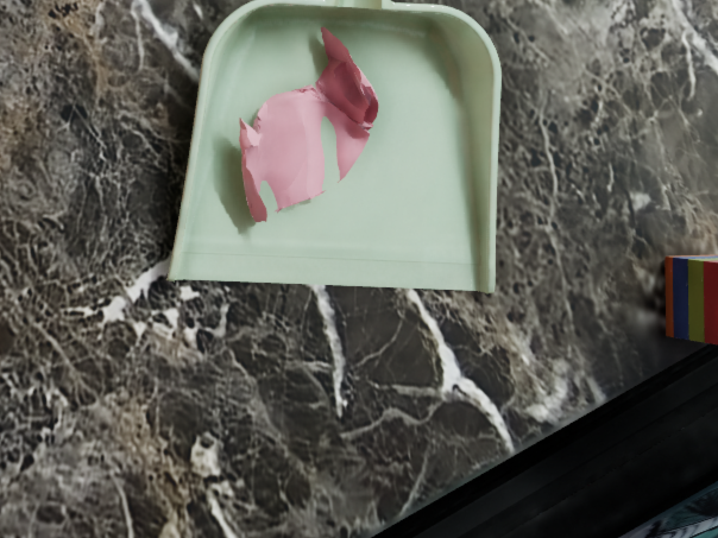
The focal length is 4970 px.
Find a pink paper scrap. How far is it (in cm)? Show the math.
Position in the image: (288, 122)
Endpoints: (246, 198), (361, 71)
Size in pixels = sqrt((361 - 246)^2 + (198 - 71)^2) = 171 px
Physical size: about 6.6 cm
Depth = focal length * physical size / size in pixels = 4970 * 6.6 / 171 = 191.8 cm
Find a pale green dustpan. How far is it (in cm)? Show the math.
Position in the image: (440, 163)
Endpoints: (207, 45), (498, 56)
Size in pixels = sqrt((498 - 207)^2 + (56 - 45)^2) = 291 px
Physical size: about 11.5 cm
Depth = focal length * physical size / size in pixels = 4970 * 11.5 / 291 = 196.4 cm
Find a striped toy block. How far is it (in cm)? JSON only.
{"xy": [680, 270], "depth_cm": 194.6}
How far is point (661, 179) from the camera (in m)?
1.963
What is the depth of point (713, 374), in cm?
202.0
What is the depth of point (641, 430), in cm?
201.3
